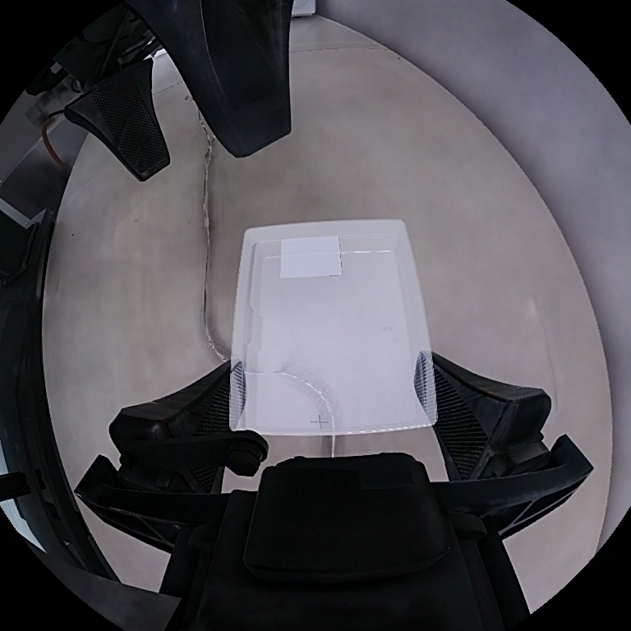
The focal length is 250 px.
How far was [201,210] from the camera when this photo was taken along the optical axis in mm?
217

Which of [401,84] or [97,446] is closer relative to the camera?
[97,446]

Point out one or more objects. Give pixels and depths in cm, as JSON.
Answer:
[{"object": "translucent case", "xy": [328, 349], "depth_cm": 10.8}]

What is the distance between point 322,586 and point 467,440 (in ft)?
0.250

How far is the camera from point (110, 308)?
0.641 feet

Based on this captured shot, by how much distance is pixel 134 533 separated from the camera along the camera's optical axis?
46mm

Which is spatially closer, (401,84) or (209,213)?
(209,213)

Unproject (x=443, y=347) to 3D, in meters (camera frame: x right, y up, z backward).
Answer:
(0.104, -0.026, -0.187)

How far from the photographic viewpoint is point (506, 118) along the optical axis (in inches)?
8.56

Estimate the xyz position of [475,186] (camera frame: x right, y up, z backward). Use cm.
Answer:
(18.5, 14.9, -22.7)

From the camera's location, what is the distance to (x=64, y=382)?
0.177 metres

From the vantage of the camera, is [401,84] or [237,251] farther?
[401,84]

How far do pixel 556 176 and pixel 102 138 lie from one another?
45.9 cm

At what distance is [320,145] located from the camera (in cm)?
23.6

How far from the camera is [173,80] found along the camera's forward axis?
0.306 m

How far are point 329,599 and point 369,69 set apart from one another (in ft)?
1.819

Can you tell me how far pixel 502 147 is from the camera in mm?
251

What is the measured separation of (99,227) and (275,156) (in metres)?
0.232
